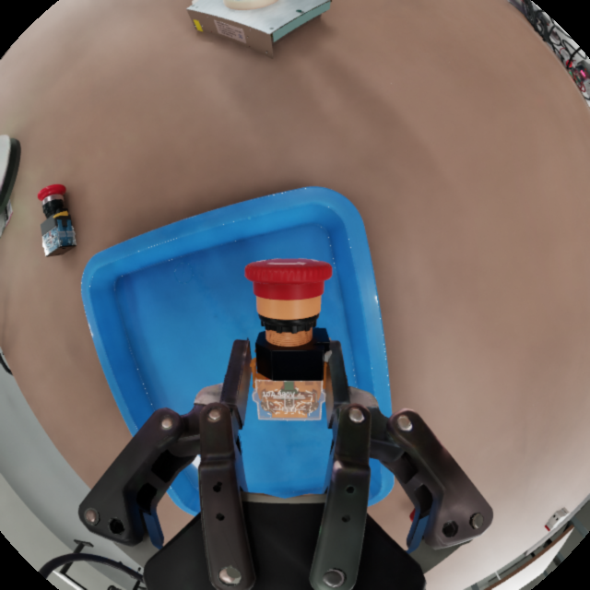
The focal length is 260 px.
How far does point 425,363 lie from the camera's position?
228 millimetres

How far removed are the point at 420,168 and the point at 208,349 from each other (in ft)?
0.854

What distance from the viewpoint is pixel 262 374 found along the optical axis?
11.8cm

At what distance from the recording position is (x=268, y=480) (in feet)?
0.812

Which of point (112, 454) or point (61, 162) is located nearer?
point (61, 162)

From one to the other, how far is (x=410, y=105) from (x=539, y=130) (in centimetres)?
21.6

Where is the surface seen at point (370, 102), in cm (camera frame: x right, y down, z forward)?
(7.2, -18.5, 19.6)

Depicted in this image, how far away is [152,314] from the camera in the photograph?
22.4 centimetres

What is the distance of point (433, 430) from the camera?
0.784 ft

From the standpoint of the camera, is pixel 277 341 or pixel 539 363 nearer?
pixel 277 341

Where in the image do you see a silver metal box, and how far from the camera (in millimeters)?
(235, 29), 160 millimeters

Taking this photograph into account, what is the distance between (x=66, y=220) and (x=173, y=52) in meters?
0.234

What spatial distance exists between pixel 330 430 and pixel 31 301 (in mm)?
424

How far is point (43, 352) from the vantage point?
0.240 meters

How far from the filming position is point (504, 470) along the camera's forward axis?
0.252m

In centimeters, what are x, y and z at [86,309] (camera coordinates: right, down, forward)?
(-20.2, 1.4, 19.5)

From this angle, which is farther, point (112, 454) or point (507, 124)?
point (112, 454)

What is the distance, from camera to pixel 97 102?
19.6 centimetres
